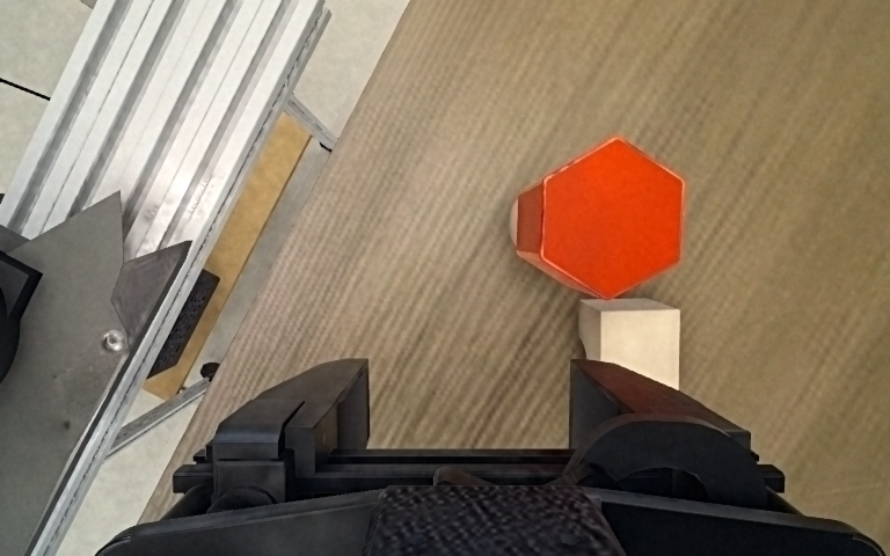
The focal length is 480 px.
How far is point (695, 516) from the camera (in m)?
0.06
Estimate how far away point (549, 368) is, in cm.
20.7
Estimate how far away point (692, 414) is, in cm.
8.3
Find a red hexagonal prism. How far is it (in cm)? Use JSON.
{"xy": [573, 227], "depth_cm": 13.0}
